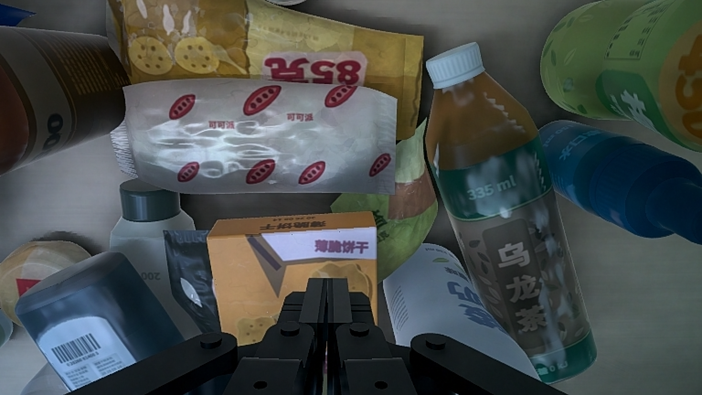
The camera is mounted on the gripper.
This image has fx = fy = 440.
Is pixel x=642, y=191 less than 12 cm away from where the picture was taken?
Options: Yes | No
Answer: No
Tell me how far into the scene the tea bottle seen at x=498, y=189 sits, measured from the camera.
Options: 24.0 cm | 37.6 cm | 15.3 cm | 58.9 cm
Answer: 24.0 cm
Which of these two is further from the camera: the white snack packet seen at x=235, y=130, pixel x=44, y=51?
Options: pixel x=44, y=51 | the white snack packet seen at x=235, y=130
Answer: the white snack packet seen at x=235, y=130
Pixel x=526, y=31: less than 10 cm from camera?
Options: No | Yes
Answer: No
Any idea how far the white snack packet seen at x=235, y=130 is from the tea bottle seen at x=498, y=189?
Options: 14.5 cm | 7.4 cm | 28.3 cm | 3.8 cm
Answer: 14.5 cm
